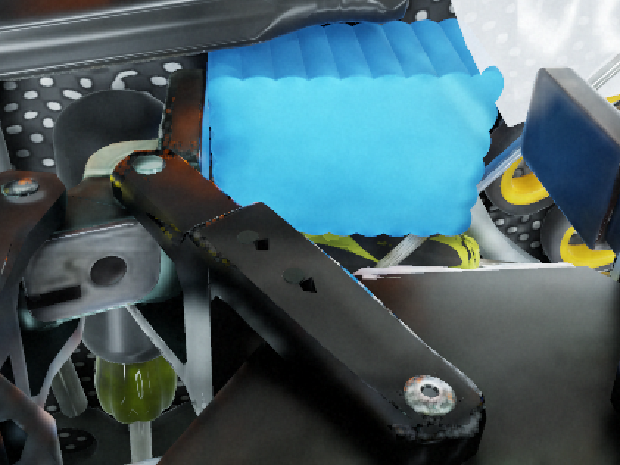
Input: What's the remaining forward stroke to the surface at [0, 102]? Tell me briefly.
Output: Estimated 0.9 inches.
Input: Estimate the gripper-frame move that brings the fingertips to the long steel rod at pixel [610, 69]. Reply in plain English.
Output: 2.3 inches to the right, 0.1 inches up and 0.2 inches forward, gripper frame.
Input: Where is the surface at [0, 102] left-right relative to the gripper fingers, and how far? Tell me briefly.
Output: Close to 3.4 inches to the left.
